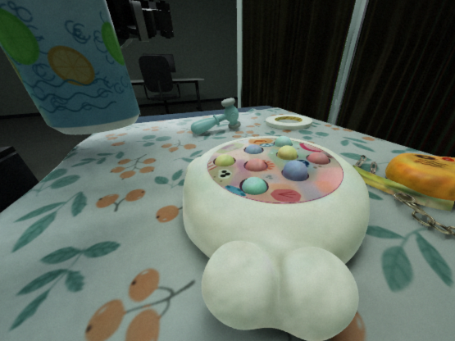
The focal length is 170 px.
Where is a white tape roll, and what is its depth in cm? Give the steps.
Location: (306, 120)
Opposite edges: (265, 122), (312, 122)
Size in pixels = 312 - 265 = 47 px
Actual size ≈ 12.3 cm
Depth = focal length × actual size / size in pixels = 170 × 12.3 / 47 = 44.5 cm
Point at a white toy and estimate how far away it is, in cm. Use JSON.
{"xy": [291, 247], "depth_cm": 9.9}
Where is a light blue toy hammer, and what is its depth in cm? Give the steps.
Location: (229, 111)
Opposite edges: (195, 121), (238, 112)
Size in pixels = √((238 - 195)² + (121 - 112)²) = 44 px
Actual size ≈ 10.7 cm
Depth = focal length × actual size / size in pixels = 170 × 10.7 / 44 = 41.3 cm
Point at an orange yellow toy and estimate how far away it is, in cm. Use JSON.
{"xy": [425, 185], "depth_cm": 18.3}
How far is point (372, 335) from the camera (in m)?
0.10
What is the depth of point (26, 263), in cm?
13.3
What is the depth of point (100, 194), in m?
0.21
